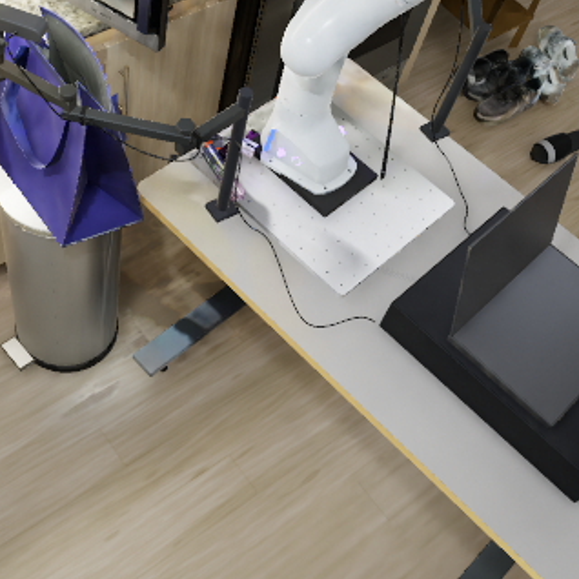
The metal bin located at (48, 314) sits 7 feet from the camera.
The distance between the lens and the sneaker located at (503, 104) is 10 feet.
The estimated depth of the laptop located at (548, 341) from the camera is 5 feet.
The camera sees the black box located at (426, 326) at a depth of 5 feet.
